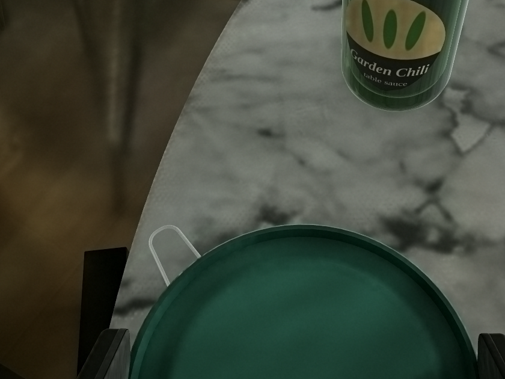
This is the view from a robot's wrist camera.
Q1. Which way is the green sauce bottle at [391, 35], left or right of the gripper jaws?
A1. Right.

Q2. How big a vertical shift, in the tool frame, aims the gripper at the green sauce bottle at [391, 35]?
A2. Up by 0.07 meters.

Q3. find the forward offset of the green sauce bottle at [391, 35] from the fingertips along the approach axis
A3. 0.09 meters.

